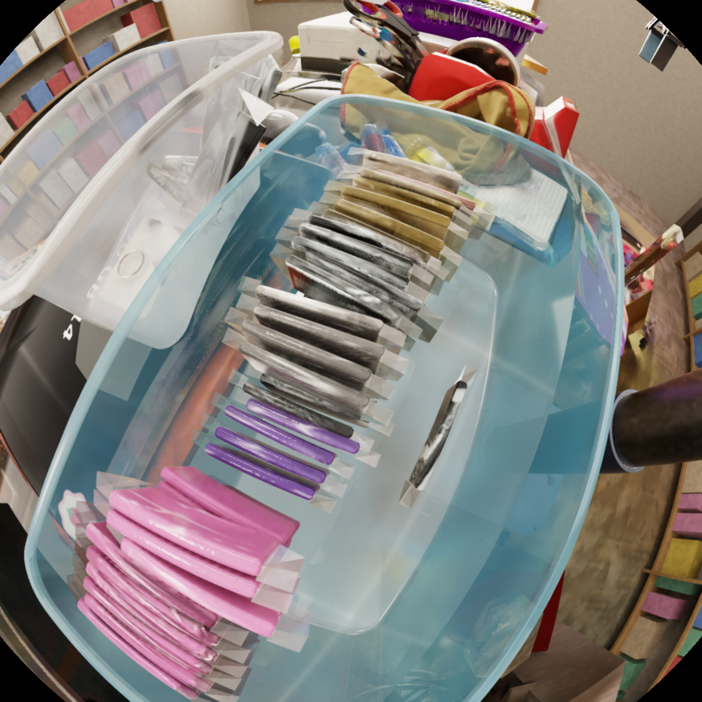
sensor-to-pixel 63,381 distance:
0.159 metres
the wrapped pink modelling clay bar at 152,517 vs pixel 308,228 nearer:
the wrapped pink modelling clay bar at 152,517
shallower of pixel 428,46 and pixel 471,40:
pixel 471,40
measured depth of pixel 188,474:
0.134 metres
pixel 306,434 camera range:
0.161 metres
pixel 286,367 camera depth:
0.141 metres
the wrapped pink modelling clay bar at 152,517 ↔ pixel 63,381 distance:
0.160 metres
